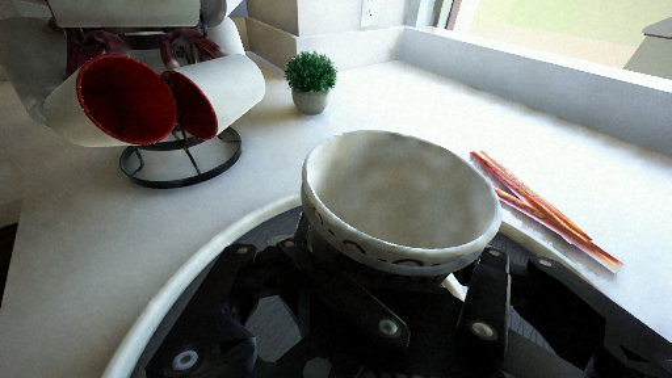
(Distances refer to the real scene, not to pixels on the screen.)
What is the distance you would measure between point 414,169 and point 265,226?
8.44 inches

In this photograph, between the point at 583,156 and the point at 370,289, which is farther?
the point at 583,156

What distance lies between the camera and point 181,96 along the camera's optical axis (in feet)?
1.13

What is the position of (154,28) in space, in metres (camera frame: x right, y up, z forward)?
(-0.268, 0.237, 0.379)

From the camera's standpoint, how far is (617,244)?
34.5 centimetres

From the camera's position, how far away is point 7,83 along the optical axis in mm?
656

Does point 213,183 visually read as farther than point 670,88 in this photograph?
No

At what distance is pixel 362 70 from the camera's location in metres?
0.86

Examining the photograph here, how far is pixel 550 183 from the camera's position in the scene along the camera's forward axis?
17.33 inches

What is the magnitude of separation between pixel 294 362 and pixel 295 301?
4.4 cm

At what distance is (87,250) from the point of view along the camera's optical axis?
305 mm

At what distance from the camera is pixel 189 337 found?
67 millimetres

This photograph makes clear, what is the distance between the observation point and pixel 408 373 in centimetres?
6.4

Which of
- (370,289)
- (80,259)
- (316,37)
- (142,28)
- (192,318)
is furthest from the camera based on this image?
(316,37)

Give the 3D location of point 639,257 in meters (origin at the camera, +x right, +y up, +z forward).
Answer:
(0.390, -0.089, 0.331)

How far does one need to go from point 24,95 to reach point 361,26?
79.4 centimetres

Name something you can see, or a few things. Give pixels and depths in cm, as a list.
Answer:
- white mug [97, 89]: 31.2 cm
- small green potted plant [320, 80]: 52.2 cm
- hanging mug [235, 92]: 32.6 cm
- orange chopstick packet [579, 239]: 33.4 cm
- black wire mug rack [215, 172]: 41.1 cm
- chopstick pack [482, 158]: 47.8 cm

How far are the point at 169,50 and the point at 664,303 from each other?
62.6 cm
